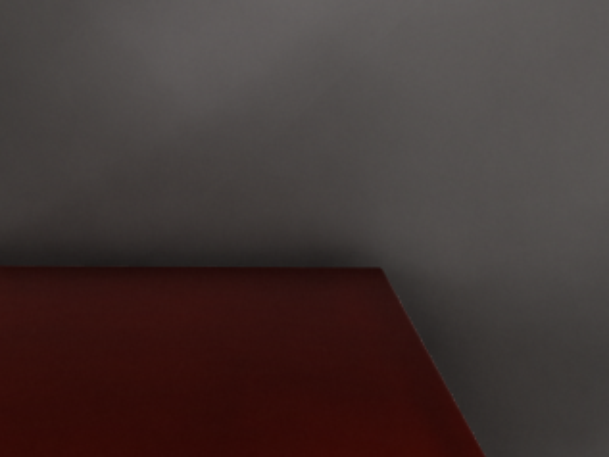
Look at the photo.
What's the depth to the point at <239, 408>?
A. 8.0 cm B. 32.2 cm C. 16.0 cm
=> A. 8.0 cm
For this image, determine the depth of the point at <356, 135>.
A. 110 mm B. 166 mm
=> A. 110 mm
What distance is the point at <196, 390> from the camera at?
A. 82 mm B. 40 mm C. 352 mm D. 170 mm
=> A. 82 mm
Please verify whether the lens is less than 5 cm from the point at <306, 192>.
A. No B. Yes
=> A. No
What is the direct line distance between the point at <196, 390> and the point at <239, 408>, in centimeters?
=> 0.5 cm
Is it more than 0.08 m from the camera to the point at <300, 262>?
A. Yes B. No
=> A. Yes
